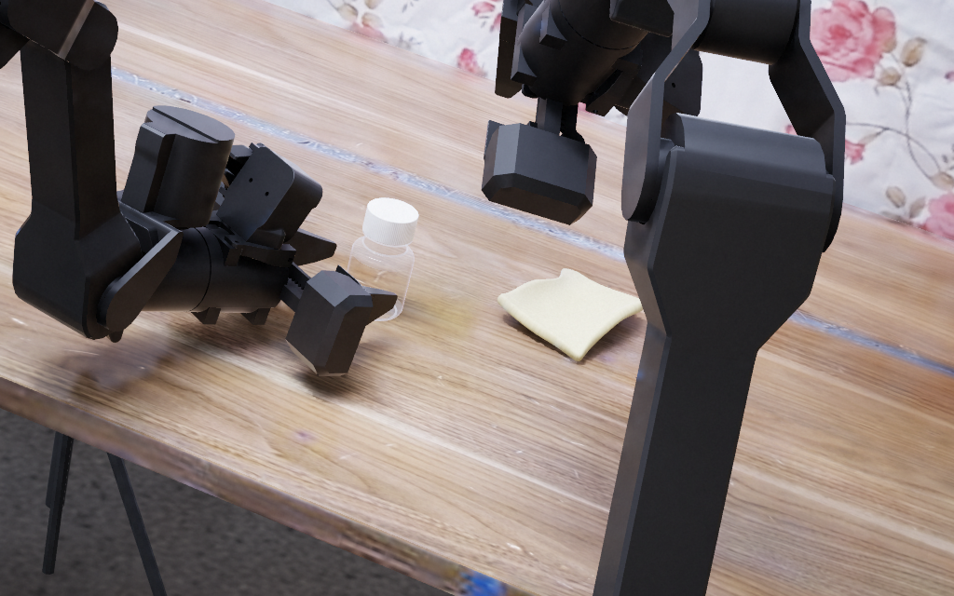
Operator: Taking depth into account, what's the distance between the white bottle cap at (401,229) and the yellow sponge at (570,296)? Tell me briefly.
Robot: roughly 0.18 meters
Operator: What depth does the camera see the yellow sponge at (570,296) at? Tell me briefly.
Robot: Estimated at 1.41 meters.
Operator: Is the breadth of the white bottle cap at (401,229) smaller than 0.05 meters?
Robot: Yes
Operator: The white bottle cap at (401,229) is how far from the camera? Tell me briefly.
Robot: Its depth is about 1.30 meters.
